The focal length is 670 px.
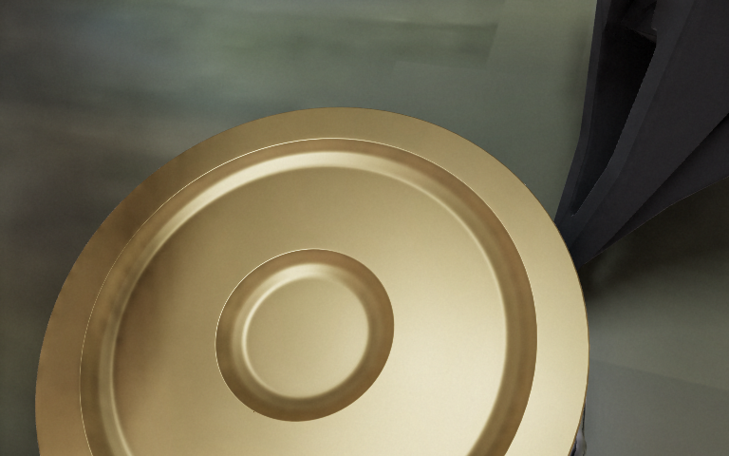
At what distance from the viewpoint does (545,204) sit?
207mm

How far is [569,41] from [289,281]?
5.89 inches

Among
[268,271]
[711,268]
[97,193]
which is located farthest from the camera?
[97,193]

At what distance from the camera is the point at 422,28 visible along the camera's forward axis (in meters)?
0.253

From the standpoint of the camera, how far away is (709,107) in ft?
0.428

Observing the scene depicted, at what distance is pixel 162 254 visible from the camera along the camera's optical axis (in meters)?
0.152

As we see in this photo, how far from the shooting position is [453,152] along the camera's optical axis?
149 mm

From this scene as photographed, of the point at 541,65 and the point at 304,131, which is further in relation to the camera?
the point at 541,65

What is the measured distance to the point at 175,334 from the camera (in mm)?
141

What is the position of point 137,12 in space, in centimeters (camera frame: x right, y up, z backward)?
(-9.5, 9.0, -28.3)

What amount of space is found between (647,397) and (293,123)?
4.50 inches

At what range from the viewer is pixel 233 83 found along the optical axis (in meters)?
0.254

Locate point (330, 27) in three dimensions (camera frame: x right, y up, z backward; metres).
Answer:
(-0.013, 0.078, -0.261)

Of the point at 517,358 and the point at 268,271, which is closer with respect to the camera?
the point at 517,358

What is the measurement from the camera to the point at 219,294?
0.144 meters

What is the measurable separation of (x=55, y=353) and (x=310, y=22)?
0.169 meters

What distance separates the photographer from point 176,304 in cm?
14.5

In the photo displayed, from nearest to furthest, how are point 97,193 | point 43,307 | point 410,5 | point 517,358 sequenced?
point 517,358 < point 43,307 < point 97,193 < point 410,5

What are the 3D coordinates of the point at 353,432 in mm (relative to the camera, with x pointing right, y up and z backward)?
(-2, -38, -125)

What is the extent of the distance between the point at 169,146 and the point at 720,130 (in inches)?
7.02

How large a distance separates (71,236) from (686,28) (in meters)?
0.195

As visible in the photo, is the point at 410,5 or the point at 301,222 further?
the point at 410,5

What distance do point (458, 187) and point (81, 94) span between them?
7.15 inches
